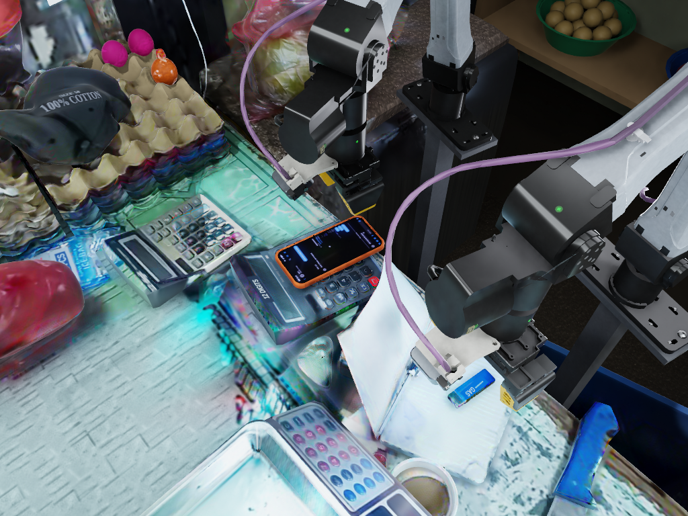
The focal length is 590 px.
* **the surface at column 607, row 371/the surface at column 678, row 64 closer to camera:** The surface at column 607, row 371.
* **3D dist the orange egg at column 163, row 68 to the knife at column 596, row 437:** 869 millimeters.
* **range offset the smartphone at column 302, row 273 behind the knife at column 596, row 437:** 140 millimeters.
